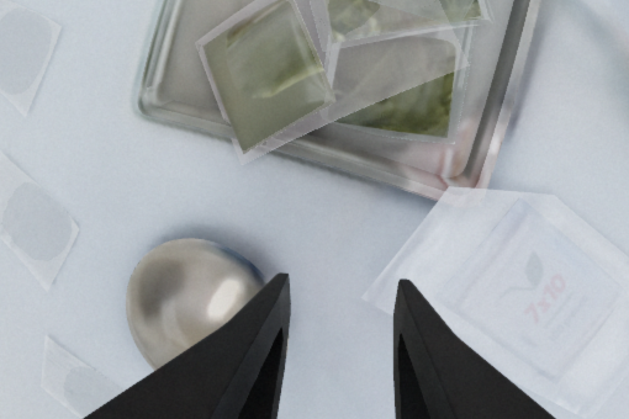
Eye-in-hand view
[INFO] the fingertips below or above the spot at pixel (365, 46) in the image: Below.
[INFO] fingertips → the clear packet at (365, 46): 9 cm.
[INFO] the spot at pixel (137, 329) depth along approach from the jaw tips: 5 cm.
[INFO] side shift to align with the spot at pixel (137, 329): Left by 11 cm.
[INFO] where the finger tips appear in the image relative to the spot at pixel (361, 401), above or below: Above.
